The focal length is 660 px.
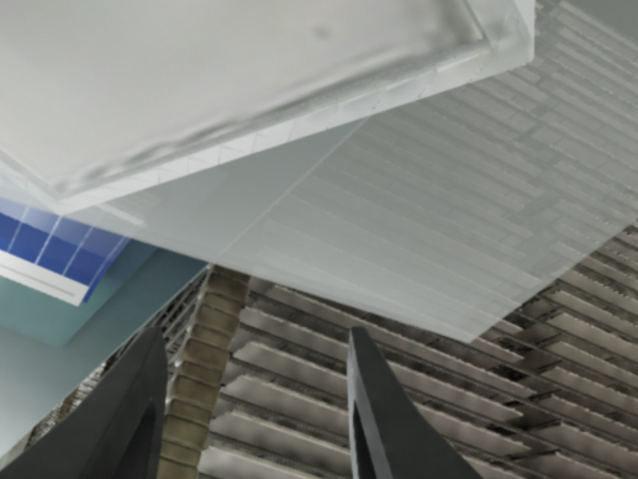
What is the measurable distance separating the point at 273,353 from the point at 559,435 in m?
0.262

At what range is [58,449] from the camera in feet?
0.310

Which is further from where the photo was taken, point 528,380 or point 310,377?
point 528,380

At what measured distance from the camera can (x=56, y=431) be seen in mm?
99

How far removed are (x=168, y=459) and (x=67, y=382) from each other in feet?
1.546

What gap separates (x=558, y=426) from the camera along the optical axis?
53.2 centimetres

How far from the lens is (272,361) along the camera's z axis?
46.4 centimetres

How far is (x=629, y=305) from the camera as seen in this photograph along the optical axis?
644mm

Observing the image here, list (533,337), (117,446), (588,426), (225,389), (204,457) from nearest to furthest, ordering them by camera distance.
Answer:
(117,446) < (204,457) < (225,389) < (588,426) < (533,337)

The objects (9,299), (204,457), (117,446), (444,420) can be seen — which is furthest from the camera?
(9,299)

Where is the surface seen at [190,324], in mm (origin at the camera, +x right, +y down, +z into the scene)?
(-85, 56, 433)

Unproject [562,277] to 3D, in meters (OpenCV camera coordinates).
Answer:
(0.227, 0.035, 0.624)

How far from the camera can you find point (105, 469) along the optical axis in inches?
3.93

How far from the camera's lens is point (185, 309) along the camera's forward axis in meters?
0.556

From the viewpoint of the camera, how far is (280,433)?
1.419 feet

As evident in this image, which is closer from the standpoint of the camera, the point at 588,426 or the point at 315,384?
the point at 315,384

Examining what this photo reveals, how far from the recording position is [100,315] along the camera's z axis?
58.8cm

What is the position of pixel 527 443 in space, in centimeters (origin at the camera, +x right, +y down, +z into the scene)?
(18.2, 17.9, 58.1)

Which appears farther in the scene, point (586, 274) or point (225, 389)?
point (586, 274)

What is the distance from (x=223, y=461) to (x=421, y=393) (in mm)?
152

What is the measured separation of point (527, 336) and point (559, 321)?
0.043 metres

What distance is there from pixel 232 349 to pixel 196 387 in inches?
4.91
